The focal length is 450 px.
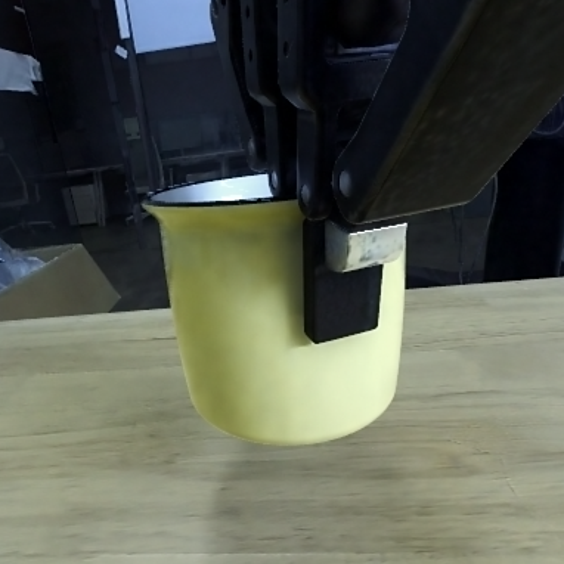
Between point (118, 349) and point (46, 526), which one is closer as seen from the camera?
point (46, 526)

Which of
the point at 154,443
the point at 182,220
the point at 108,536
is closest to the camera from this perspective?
the point at 182,220

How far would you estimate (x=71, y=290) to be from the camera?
4.982 ft

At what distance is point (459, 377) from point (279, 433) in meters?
0.159

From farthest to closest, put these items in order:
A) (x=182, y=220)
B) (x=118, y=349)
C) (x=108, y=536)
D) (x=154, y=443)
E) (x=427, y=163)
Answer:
(x=118, y=349) > (x=154, y=443) > (x=108, y=536) > (x=182, y=220) > (x=427, y=163)

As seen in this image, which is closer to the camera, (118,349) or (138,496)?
(138,496)

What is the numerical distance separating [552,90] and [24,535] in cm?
21.8

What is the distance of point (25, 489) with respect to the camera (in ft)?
0.628

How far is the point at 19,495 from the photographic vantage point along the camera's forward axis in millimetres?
188

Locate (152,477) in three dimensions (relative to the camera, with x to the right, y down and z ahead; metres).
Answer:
(-0.061, 0.092, 0.196)

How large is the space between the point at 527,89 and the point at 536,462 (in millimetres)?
179

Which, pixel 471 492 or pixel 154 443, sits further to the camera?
pixel 154 443

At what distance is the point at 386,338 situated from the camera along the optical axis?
15.0cm

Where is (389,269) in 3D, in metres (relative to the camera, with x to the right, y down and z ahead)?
(0.032, -0.003, 0.143)

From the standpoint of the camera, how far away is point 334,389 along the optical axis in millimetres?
142

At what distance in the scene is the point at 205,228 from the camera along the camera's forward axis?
0.421 ft

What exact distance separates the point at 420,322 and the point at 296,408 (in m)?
0.224

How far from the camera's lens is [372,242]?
10.8 centimetres

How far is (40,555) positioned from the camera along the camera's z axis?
15.7 cm

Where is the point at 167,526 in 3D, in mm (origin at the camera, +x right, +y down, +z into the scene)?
(-47, 99, 169)

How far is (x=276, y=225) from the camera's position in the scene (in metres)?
0.123

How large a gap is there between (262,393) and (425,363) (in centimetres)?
17.3

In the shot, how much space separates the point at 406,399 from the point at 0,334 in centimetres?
35.3
